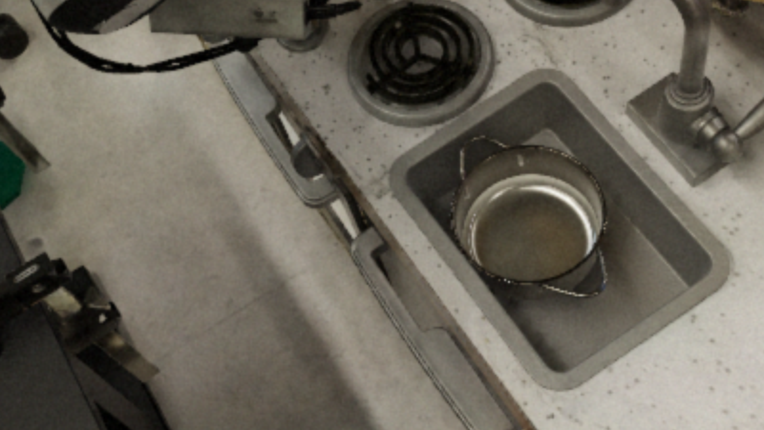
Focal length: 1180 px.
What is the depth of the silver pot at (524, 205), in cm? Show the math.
Physical size ≈ 13.3 cm
Edge pixels: (529, 145), (529, 300)
Size in the image = 300 − 145 = 155 px
Depth = focal length × physical size ÷ size in the image = 1180 × 13.3 ÷ 155 = 101.3 cm
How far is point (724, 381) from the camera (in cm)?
89.1
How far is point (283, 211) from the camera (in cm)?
168.0
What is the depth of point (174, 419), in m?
1.57
